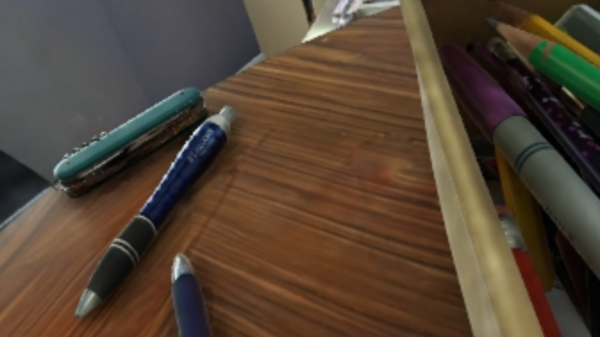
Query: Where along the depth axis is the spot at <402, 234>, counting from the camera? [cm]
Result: 25 cm
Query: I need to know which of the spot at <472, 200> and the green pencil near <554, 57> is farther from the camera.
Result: the green pencil near <554, 57>
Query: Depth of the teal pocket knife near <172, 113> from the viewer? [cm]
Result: 34 cm
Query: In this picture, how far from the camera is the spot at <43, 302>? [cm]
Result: 28 cm
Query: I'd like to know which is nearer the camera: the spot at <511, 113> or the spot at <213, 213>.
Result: the spot at <511, 113>
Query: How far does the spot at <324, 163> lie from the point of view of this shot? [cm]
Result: 30 cm
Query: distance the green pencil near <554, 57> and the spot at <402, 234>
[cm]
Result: 10 cm
